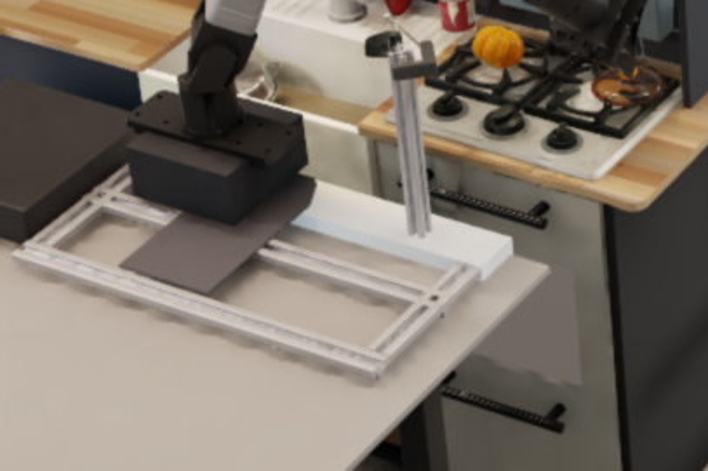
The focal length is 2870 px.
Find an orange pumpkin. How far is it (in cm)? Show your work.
Pixel: (494, 42)
Edges: (476, 36), (520, 59)
Apparent span = sqrt((520 - 476)**2 + (59 - 36)**2) = 50 px
Actual span ~ 5.9 cm
Depth = focal length * actual span / apparent span = 2870 * 5.9 / 50 = 338.7 cm
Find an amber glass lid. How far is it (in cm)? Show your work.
Pixel: (613, 80)
Edges: (591, 89), (665, 84)
Apparent span = sqrt((665 - 591)**2 + (89 - 84)**2) = 74 px
Actual span ~ 8.7 cm
Depth = focal length * actual span / apparent span = 2870 * 8.7 / 74 = 337.4 cm
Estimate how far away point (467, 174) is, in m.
3.31
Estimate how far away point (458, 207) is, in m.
3.35
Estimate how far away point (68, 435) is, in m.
2.88
